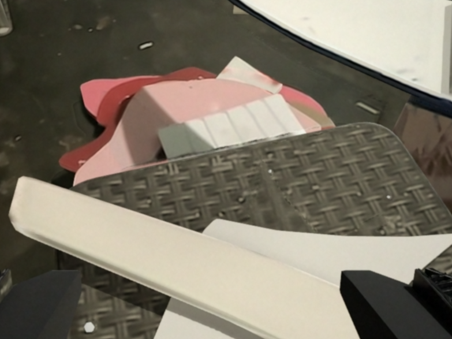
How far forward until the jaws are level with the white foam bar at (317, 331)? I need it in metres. 0.086 metres
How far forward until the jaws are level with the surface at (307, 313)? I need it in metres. 0.094 metres
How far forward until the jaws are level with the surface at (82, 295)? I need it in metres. 0.121 metres
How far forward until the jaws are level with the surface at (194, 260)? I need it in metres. 0.121 metres
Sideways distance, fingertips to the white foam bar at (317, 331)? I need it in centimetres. right 6.9 centimetres
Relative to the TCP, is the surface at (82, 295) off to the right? nope
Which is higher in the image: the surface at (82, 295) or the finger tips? the finger tips
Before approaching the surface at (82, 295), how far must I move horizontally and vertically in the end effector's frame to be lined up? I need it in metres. left 0.081 metres, down 0.099 metres
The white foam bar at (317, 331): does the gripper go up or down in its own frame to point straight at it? down
